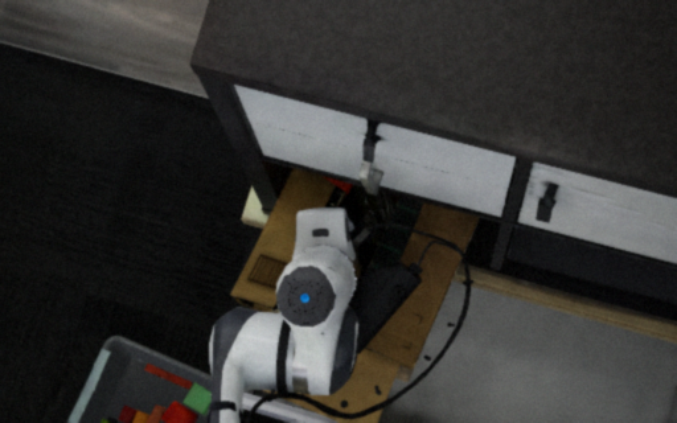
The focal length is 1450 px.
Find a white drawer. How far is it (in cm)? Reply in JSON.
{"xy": [349, 157], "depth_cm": 183.3}
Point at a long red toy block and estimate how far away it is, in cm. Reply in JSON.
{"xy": [176, 381], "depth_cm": 312.5}
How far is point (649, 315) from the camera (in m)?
2.237
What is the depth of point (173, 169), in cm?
325.2
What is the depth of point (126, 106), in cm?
329.2
